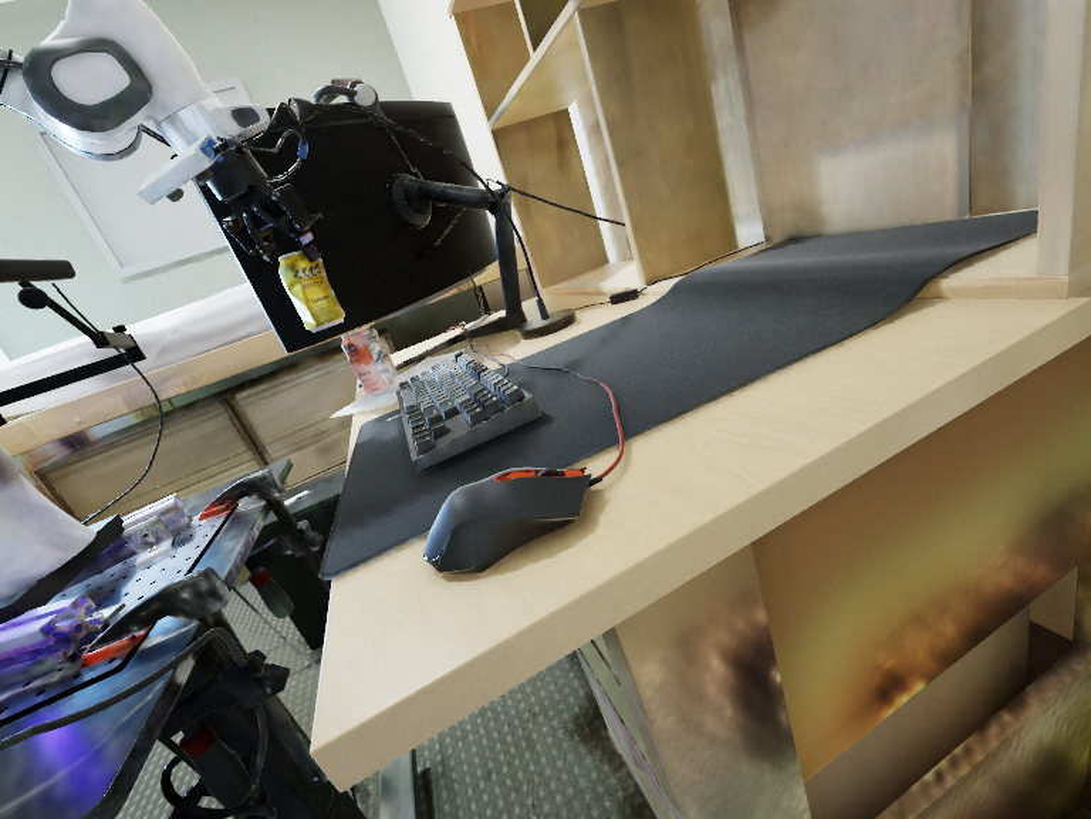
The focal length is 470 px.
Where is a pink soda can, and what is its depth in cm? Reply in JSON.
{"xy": [375, 366], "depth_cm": 84.1}
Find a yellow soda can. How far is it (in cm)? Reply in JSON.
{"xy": [297, 268], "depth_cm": 71.2}
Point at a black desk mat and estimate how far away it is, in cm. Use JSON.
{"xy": [743, 319], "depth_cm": 55.5}
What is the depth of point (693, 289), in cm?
73.3
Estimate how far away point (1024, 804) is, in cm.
57.2
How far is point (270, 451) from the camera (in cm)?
198.3
